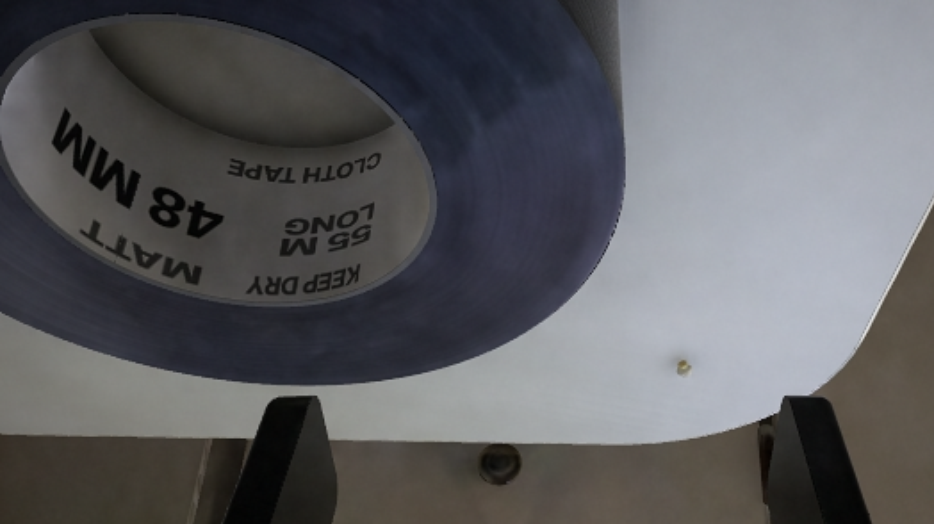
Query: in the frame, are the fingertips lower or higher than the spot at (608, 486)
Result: Higher.
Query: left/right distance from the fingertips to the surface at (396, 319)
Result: Left: 3.7 cm.
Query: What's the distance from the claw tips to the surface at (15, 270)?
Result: 13.3 cm.
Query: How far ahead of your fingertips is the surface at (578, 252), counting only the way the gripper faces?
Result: 6.2 cm.
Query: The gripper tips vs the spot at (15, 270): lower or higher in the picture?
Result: Lower.
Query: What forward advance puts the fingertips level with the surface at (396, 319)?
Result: 7.0 cm.
